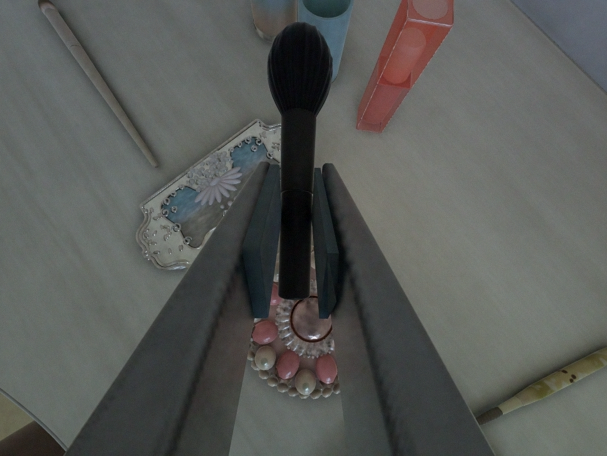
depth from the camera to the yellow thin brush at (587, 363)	13.6cm
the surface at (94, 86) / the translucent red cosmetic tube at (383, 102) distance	21.2cm
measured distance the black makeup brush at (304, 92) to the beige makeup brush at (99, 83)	17.4cm
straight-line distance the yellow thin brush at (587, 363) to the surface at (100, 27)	42.4cm
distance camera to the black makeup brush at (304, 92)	7.9cm
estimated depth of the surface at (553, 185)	16.3cm
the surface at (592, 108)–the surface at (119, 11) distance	39.7cm
